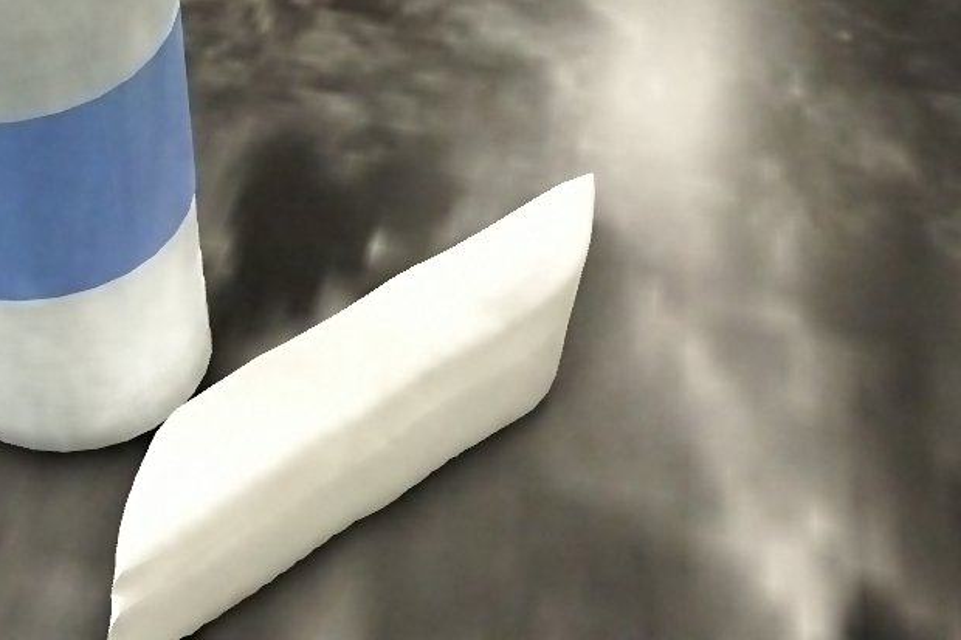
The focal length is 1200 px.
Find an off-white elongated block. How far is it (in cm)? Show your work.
Pixel: (459, 320)
Edges: (116, 566), (585, 256)
Size in the image = √((585 − 116)² + (566 − 256)²) = 562 px
True size ≈ 13.6 cm
Distance from the camera = focal length × true size ÷ size in the image = 1200 × 13.6 ÷ 562 = 29.0 cm
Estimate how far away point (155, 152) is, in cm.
22.5
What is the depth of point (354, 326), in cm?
29.0
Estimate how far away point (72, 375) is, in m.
0.265
